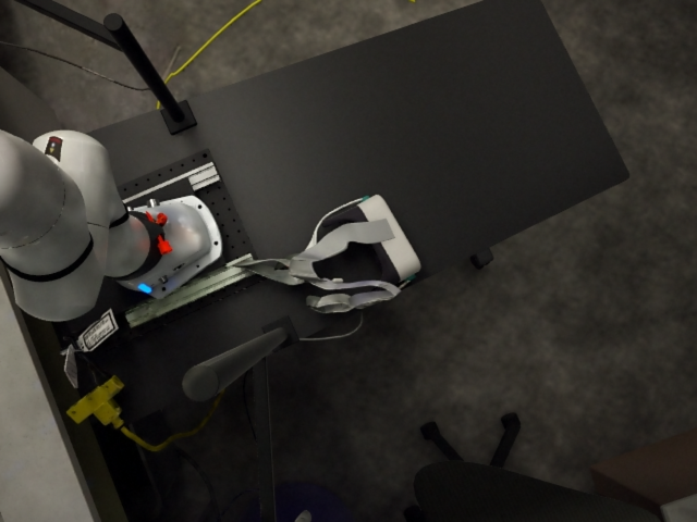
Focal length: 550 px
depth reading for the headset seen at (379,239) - 1.1 meters
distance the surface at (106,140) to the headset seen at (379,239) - 0.6 meters
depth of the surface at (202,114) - 1.2 meters
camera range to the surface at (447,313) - 2.0 meters
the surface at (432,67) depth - 1.2 meters
